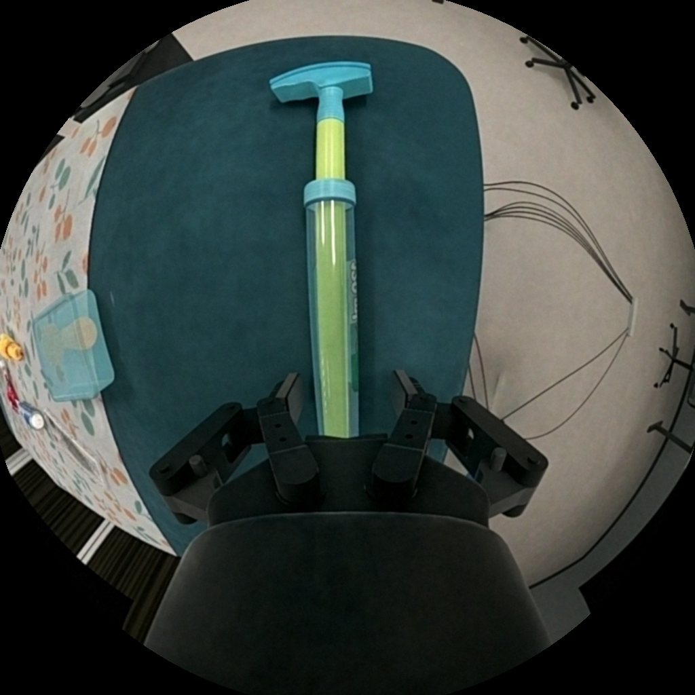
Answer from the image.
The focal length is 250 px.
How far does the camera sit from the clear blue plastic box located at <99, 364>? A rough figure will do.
approximately 6 inches
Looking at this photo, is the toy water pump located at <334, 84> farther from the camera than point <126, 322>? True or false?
false
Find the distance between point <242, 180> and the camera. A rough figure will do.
approximately 5 inches
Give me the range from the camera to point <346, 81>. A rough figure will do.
approximately 4 inches
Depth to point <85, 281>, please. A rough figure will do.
approximately 6 inches
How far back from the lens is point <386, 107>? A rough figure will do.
approximately 5 inches
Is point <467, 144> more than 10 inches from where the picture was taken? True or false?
false
